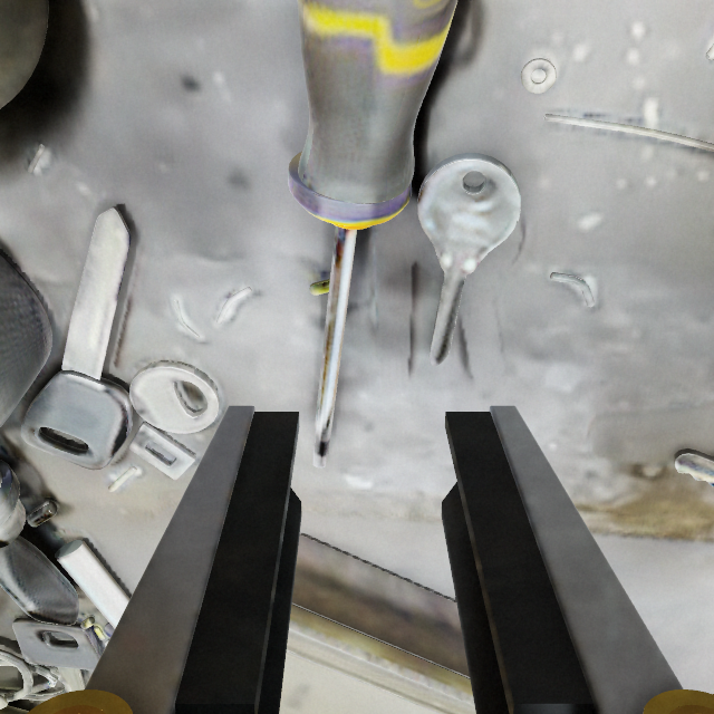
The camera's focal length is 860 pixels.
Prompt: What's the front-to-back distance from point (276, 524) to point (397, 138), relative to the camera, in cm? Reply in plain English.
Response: The depth offset of point (397, 138) relative to point (276, 524) is 4.4 cm.

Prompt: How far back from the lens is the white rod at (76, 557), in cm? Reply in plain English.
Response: The camera depth at the white rod at (76, 557) is 26.6 cm.

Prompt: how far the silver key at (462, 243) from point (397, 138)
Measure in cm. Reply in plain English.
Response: The distance separating the silver key at (462, 243) and point (397, 138) is roughly 3.8 cm.

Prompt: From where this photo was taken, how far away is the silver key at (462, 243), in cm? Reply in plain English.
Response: Seen from the camera, the silver key at (462, 243) lies at a depth of 18.5 cm.

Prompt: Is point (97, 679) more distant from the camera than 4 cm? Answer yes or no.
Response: yes

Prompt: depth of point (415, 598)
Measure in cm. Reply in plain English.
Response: Along the camera's viewing axis, point (415, 598) is 25.8 cm out.

